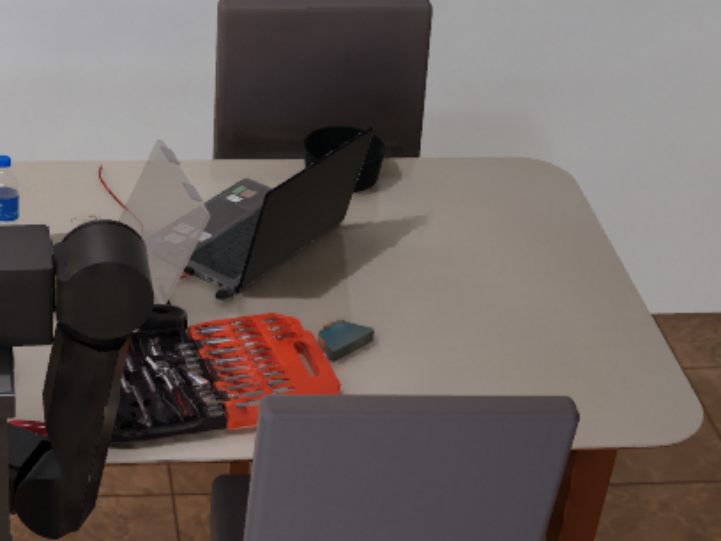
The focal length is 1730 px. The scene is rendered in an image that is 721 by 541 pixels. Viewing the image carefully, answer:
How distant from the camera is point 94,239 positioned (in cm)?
219.4

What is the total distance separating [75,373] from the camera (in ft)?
7.378

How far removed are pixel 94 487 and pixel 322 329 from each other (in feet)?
2.040

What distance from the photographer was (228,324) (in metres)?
2.882

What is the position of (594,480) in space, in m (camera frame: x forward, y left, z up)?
(2.929, -0.385, -0.347)

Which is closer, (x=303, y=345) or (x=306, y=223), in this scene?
(x=303, y=345)

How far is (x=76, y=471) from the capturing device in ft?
7.644

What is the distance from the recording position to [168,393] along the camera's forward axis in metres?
2.706

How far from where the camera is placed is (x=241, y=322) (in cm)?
288.8

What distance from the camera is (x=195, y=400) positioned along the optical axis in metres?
2.698

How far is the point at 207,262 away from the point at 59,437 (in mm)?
798

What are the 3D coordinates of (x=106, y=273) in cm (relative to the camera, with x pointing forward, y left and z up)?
(216.1, 31.7, -0.3)

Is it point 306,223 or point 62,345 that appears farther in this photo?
point 306,223

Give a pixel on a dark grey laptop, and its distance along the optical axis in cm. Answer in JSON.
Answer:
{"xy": [318, 193], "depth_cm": 304.3}

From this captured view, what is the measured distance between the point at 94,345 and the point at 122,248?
14.0 cm

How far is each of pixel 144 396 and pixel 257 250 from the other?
0.385 meters

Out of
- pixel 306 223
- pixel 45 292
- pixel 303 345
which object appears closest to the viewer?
pixel 45 292

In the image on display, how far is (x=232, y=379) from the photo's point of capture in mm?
2756

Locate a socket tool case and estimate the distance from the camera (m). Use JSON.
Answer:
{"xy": [258, 342], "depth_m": 2.846}
